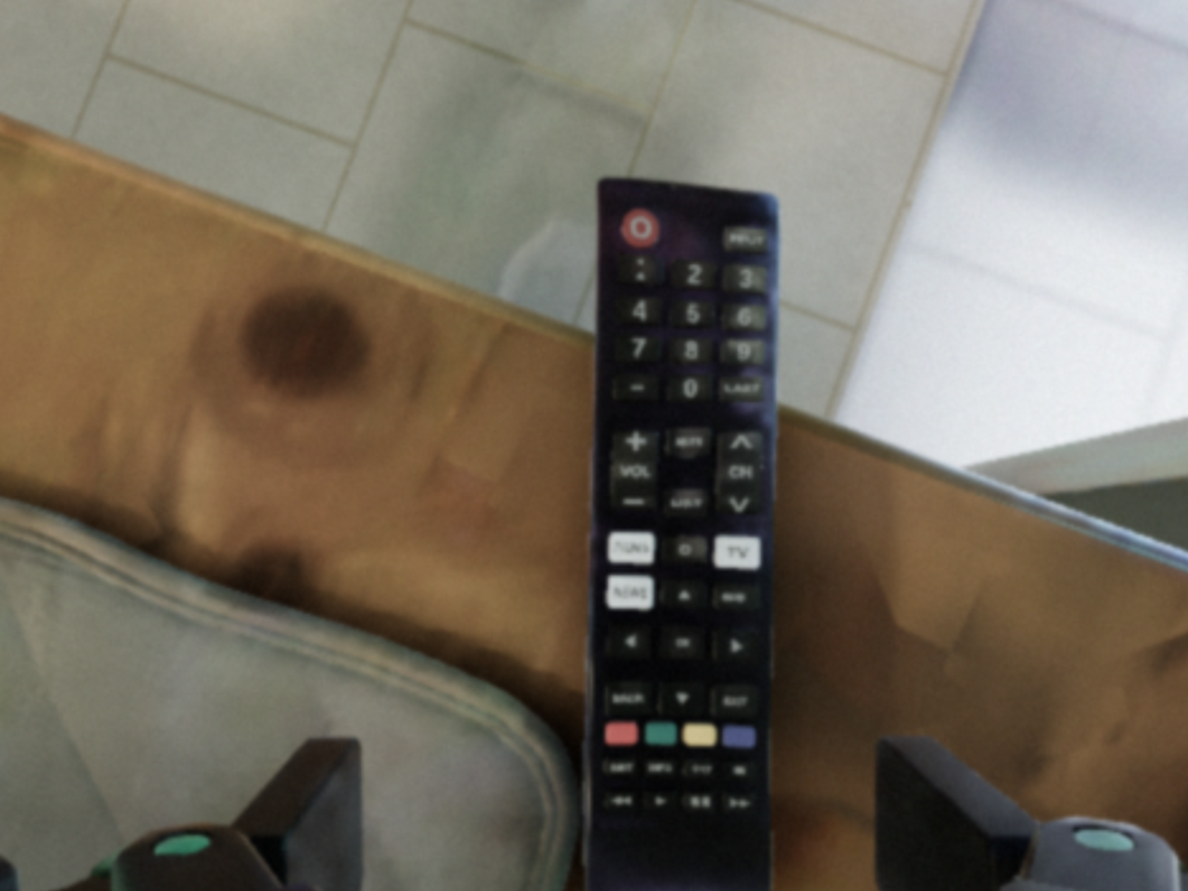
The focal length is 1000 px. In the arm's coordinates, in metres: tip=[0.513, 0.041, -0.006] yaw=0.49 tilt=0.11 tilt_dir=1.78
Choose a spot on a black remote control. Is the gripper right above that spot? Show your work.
Black remote control: at (644, 627)
Going straight down, the gripper lands at: (590, 705)
Gap right in the picture ≈ 0.012 m
Gap up in the picture ≈ 0.018 m
Picture right, in the arm's axes = (cos(yaw), sin(yaw)) = (cos(0.49), sin(0.49)) = (0.882, 0.471)
Picture up, in the arm's axes = (-sin(yaw), cos(yaw)) = (-0.471, 0.882)
Move = gap right · picture right + gap up · picture up = 0.012 · (0.882, 0.471) + 0.018 · (-0.471, 0.882) = (0.002, 0.022) m
New position = tip + move = (0.513, 0.041) + (0.002, 0.022) = (0.515, 0.063) m
Distance to move = √(0.002² + 0.022²) = 0.022 m
Lined up (within 0.02 m)? 0.022 ≥ 0.02, so no
